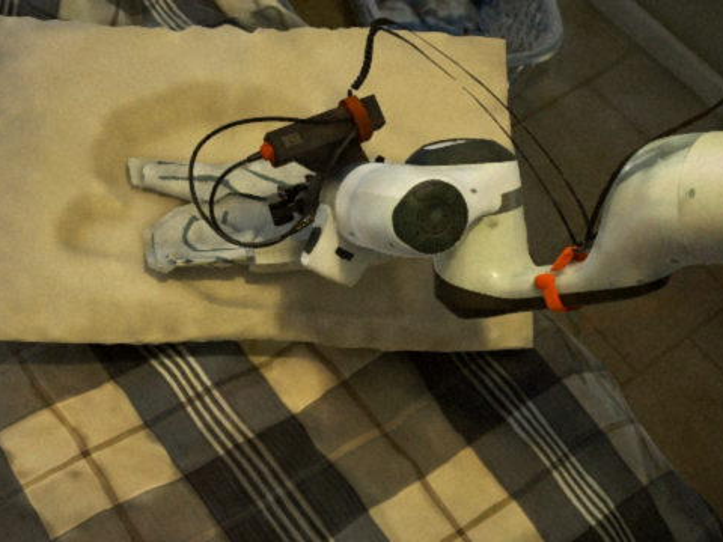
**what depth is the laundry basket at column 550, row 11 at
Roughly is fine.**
Approx. 2.3 meters.

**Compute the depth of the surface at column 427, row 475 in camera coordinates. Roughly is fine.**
Approx. 1.3 meters.

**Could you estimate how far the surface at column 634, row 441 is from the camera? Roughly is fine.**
Approx. 1.4 meters.

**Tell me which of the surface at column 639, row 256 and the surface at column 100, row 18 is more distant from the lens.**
The surface at column 100, row 18.

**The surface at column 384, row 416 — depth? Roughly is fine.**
Approx. 1.3 meters.

